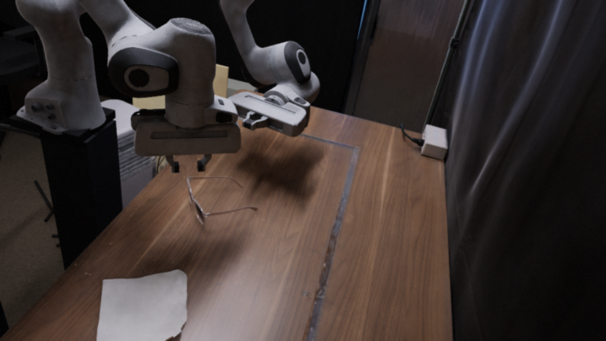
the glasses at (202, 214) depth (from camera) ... 0.995 m
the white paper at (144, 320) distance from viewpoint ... 0.802 m
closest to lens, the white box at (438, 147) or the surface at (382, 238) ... the surface at (382, 238)
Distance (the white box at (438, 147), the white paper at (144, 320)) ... 0.985 m
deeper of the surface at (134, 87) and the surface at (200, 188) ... the surface at (200, 188)
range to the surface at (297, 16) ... 2.626 m
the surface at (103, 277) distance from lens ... 0.865 m
